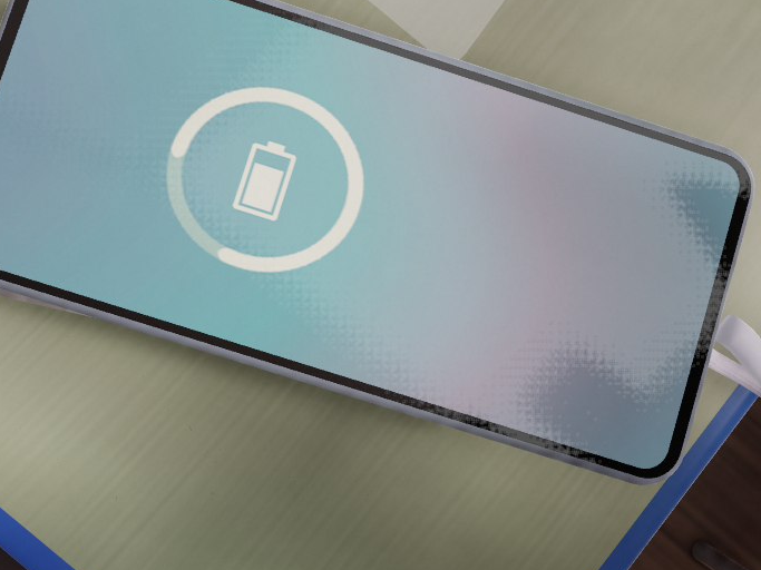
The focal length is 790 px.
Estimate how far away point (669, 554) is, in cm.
92.0
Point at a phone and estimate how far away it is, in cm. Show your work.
Position in the image: (178, 80)
Endpoints: (293, 378), (403, 41)
Span in the image = √((403 - 293)² + (378 - 41)²) = 354 px
Physical span ≈ 7.2 cm
Distance = focal length · physical span / span in the image = 790 · 7.2 / 354 = 16.1 cm
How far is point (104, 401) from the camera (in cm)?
20.1
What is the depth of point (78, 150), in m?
0.16
